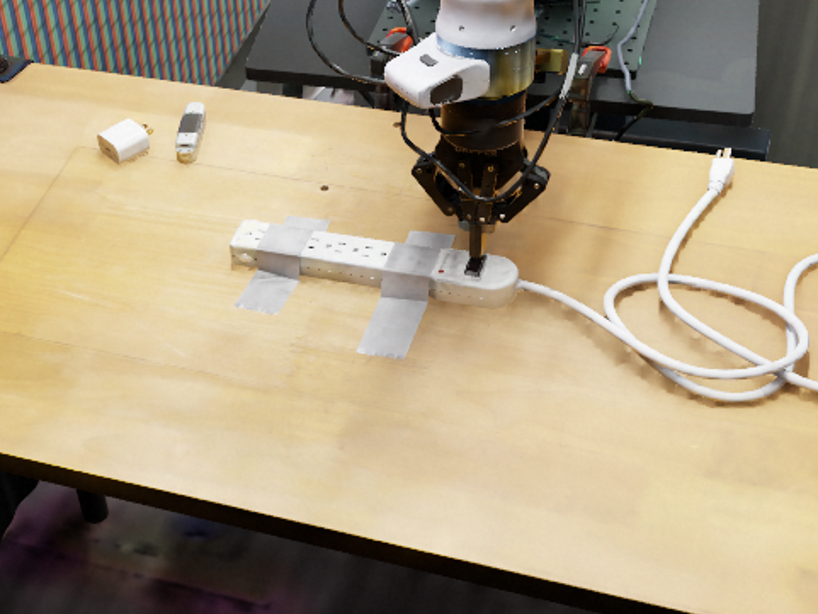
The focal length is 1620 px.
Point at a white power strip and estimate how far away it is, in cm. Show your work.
Position in the image: (446, 286)
Edge pixels: (432, 272), (520, 286)
Size in the image = sqrt((520 - 432)^2 + (286 - 272)^2) = 89 px
Real size ≈ 8.5 cm
Distance from the camera = focal length * real size / size in the image = 1620 * 8.5 / 89 = 154.7 cm
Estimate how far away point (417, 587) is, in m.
2.27
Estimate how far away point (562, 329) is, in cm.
153.1
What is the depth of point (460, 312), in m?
1.56
